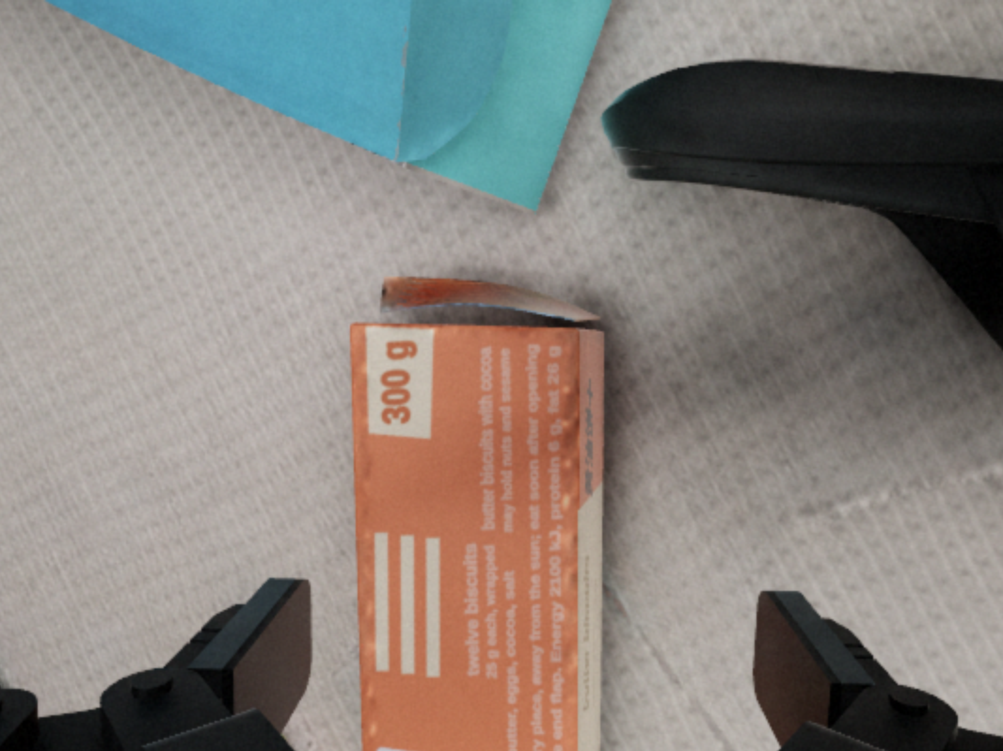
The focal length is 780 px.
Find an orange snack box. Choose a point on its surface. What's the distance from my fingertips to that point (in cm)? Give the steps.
Where the fingertips would meet: pixel (534, 618), depth ≈ 15.5 cm
Orange snack box: pixel (454, 422), depth ≈ 27.0 cm
Ahead = object depth - fingertip depth = 27.0 - 15.5 = 11.5 cm
Right of the fingertips ≈ -3.1 cm
Down from the fingertips ≈ -3.2 cm
Total distance = √(ahead² + right² + down²) = √(11.5² + (-3.1)² + (-3.2)²) = 12.3 cm
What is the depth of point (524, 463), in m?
0.27
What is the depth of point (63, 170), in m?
0.35
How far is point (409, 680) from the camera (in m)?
0.28
